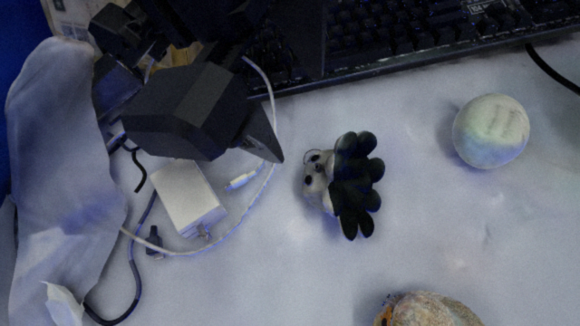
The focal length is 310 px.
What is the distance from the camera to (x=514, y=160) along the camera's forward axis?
0.305 metres

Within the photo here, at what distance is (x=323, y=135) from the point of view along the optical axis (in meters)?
0.336

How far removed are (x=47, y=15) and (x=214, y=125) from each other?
0.384 metres

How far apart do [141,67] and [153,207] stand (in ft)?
0.614

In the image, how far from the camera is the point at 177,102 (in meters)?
0.135

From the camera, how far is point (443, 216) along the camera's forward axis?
0.930 feet

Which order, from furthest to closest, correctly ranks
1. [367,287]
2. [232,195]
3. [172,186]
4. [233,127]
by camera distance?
[232,195] > [172,186] > [367,287] > [233,127]

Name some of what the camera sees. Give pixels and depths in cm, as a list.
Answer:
- black cables [114, 321]: 25.8 cm
- crumpled translucent sheet [59, 156]: 27.1 cm
- white charging cable [130, 235]: 27.2 cm
- white ovoid [479, 129]: 27.4 cm
- white charger plug [197, 217]: 26.9 cm

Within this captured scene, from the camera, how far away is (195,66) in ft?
0.488

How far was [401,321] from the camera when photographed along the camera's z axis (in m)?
0.197

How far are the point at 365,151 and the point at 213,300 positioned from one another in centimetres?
18.4

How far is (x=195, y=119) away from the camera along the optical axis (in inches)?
5.22

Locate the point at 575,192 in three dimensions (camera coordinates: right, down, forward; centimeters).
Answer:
(26.4, 2.7, 28.5)

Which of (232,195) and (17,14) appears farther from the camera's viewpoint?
(17,14)

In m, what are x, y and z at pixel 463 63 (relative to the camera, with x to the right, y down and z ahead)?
(0.209, -0.119, 0.369)

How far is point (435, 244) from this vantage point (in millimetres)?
272

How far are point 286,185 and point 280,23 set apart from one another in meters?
0.149

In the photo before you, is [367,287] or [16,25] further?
[16,25]
